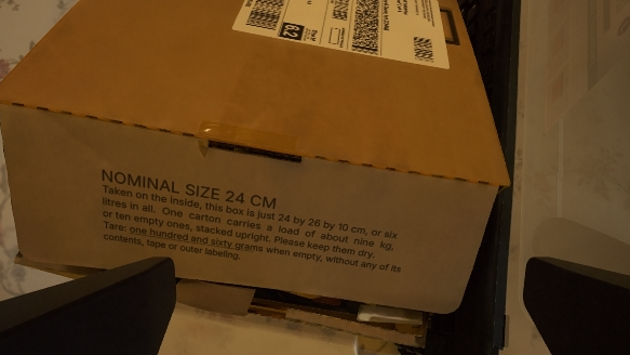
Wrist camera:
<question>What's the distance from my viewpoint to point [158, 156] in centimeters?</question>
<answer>The depth is 22.4 centimetres.</answer>
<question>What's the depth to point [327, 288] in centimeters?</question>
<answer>Depth: 25.8 centimetres.</answer>
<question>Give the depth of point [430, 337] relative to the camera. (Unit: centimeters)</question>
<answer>Maybe 30.9 centimetres.</answer>
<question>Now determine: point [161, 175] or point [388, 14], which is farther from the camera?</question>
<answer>Point [388, 14] is further.</answer>
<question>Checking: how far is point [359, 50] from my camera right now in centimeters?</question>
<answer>28.8 centimetres from the camera.</answer>
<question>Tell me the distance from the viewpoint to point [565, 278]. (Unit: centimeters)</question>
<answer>7.2 centimetres.</answer>
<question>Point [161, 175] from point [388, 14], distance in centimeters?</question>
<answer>They're about 21.3 centimetres apart.</answer>
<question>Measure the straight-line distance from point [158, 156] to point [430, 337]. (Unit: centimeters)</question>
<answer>Straight line: 23.0 centimetres.</answer>
